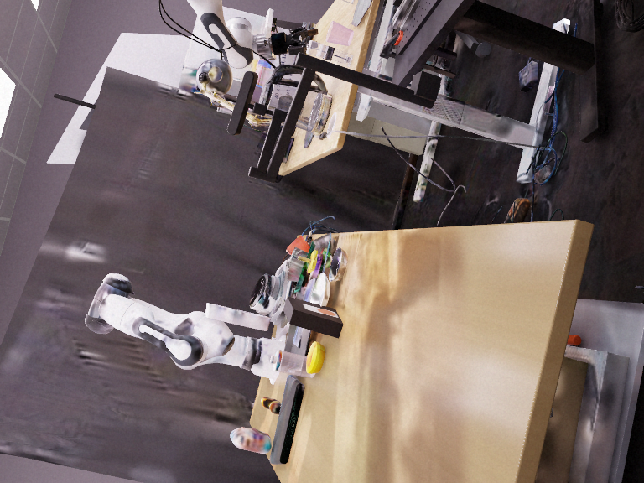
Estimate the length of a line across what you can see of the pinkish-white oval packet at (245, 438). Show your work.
Actual span ≈ 13.6 cm
Endpoints: (230, 435), (271, 443)
Apparent span = √((271 − 230)² + (443 − 435)²) = 42 px
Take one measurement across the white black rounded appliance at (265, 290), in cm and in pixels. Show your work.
Actual span ≈ 14.4 cm
Endpoints: (258, 312), (270, 276)
Apparent span = √((270 − 258)² + (312 − 276)²) = 38 px
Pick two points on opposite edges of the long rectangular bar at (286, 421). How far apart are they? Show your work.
Actual span ≈ 26.7 cm
Endpoints: (278, 464), (296, 378)
Apparent span = √((296 − 278)² + (464 − 378)²) = 88 px
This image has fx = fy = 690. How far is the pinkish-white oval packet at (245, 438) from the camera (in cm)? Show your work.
Depth = focal length × actual span / apparent span = 690 × 13.6 / 42 = 223.4 cm
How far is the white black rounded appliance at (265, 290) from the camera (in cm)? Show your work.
Depth = focal length × actual span / apparent span = 690 × 14.4 / 38 = 261.5 cm
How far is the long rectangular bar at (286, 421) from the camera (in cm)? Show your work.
Depth = focal length × actual span / apparent span = 690 × 26.7 / 88 = 209.4 cm
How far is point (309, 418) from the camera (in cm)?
204.1
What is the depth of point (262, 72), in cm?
352.6
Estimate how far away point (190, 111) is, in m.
3.446
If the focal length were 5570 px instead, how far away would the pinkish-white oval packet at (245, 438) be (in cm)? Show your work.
Depth = focal length × actual span / apparent span = 5570 × 13.6 / 42 = 1803.6 cm
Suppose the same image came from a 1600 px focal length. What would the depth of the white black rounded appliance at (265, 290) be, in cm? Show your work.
Depth = focal length × actual span / apparent span = 1600 × 14.4 / 38 = 606.3 cm
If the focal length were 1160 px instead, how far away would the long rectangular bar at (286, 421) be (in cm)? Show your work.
Depth = focal length × actual span / apparent span = 1160 × 26.7 / 88 = 352.0 cm
